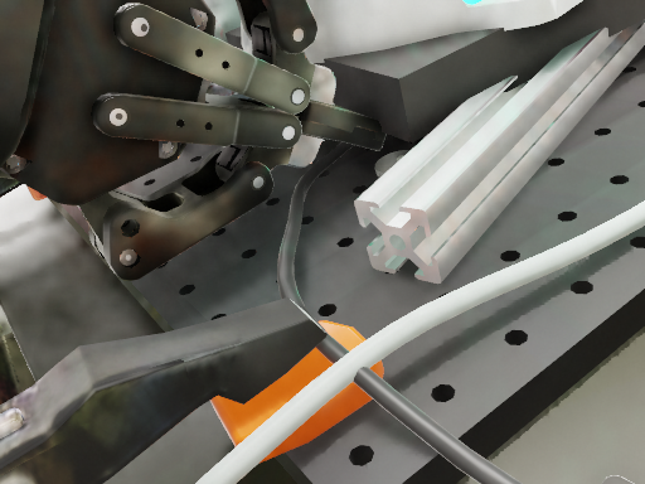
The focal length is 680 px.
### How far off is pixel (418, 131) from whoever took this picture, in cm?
23.6

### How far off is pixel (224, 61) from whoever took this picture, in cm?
20.1

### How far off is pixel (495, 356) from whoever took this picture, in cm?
17.1

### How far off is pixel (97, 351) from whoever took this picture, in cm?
15.3

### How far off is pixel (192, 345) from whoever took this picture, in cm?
15.5

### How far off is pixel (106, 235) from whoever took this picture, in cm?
20.8

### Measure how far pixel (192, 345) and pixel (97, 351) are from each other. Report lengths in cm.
2.1

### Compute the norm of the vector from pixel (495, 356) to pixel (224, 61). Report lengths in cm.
11.3

